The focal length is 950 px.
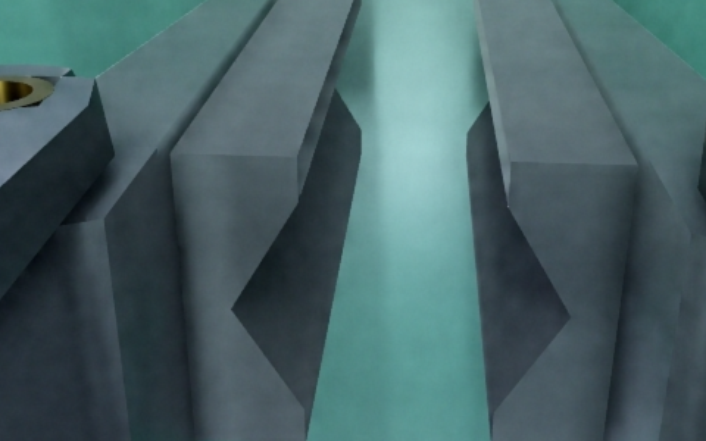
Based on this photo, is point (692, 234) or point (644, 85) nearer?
point (692, 234)

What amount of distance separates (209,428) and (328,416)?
84mm

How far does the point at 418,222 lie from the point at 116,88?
0.235ft

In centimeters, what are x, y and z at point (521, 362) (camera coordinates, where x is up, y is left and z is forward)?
(-1.0, -1.1, 6.3)

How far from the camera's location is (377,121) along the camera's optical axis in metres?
0.126

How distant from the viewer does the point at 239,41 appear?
0.077m

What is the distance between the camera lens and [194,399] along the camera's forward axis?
2.53 inches

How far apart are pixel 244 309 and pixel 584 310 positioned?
0.022 meters

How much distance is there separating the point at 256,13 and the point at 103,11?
0.143ft

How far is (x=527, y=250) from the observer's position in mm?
73

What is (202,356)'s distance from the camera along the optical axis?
6.3 cm

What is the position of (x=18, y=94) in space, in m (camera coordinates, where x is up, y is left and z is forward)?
(0.006, 0.017, 0.050)

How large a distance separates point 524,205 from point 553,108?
11mm

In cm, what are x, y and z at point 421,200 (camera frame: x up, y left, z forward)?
(0.3, -0.9, 13.0)

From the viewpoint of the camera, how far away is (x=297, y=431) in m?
0.065

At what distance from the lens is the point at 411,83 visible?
4.84 inches

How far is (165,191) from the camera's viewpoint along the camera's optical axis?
5.6 centimetres

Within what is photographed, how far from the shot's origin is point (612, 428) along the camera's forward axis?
0.061 m

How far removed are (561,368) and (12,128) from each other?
37 millimetres
